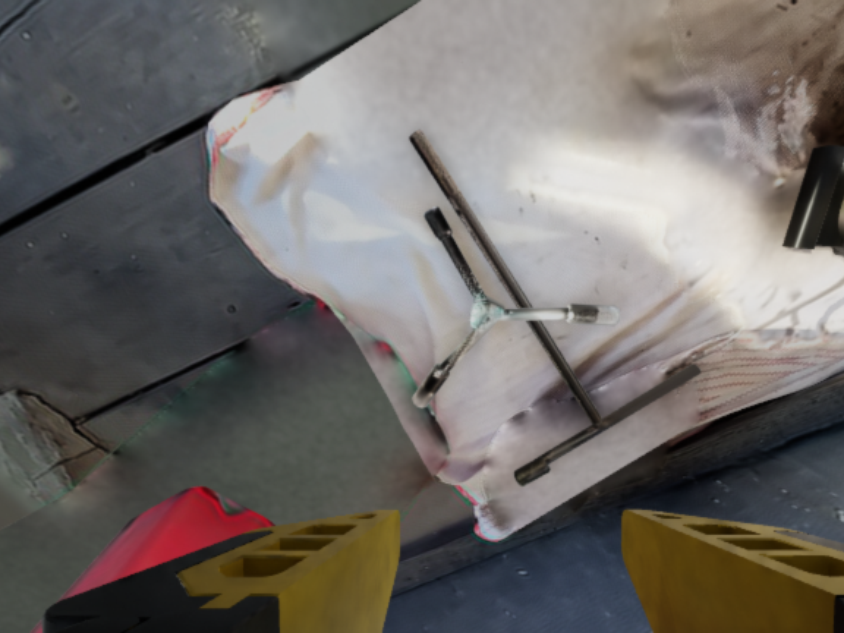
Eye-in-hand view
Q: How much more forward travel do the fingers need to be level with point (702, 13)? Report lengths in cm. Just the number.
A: 16.0
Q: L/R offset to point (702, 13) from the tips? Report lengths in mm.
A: right: 149
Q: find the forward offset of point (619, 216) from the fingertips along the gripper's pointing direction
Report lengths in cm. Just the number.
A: 19.7
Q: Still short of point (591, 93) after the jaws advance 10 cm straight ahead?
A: yes
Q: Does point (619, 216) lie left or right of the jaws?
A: right
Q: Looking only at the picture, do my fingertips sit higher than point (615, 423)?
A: no
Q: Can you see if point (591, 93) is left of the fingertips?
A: no
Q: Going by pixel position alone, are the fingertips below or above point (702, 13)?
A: below
